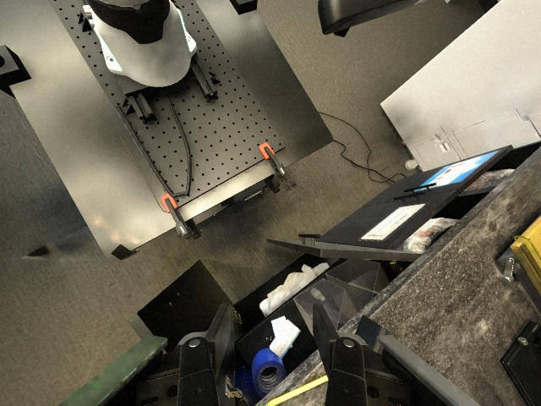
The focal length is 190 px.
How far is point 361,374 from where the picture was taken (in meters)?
0.071

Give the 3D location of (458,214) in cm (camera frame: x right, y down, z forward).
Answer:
(74.8, 4.5, 75.9)

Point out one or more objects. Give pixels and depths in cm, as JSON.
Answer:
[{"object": "cabinet door", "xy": [397, 223], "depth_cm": 75.6}, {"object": "yellow pencil", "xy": [273, 402], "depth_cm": 33.7}]

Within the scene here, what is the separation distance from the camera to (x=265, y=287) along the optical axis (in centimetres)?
107.5

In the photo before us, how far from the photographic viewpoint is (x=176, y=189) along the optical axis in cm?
42.1

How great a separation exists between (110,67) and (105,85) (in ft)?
0.197

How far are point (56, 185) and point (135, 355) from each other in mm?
1492

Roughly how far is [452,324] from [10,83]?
1.095 m

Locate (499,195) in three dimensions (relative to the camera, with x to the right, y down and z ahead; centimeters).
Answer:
(63.7, -2.0, 53.1)

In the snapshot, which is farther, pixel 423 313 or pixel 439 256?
pixel 439 256

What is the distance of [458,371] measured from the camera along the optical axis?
1.394ft

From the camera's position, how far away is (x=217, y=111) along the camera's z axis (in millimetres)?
466

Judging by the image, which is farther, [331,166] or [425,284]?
[331,166]

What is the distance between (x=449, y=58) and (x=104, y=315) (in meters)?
2.338

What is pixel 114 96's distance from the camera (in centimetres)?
42.4

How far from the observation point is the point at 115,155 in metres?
0.418

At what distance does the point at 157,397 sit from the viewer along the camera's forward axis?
7.7 centimetres
